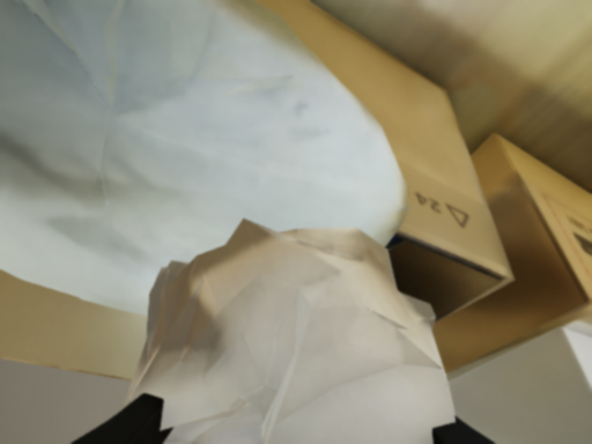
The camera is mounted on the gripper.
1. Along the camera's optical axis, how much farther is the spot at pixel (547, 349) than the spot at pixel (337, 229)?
176 mm
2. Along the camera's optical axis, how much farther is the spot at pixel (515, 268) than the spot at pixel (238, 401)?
196 mm
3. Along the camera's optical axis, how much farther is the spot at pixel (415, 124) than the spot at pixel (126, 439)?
167 mm
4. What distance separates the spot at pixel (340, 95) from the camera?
139 mm
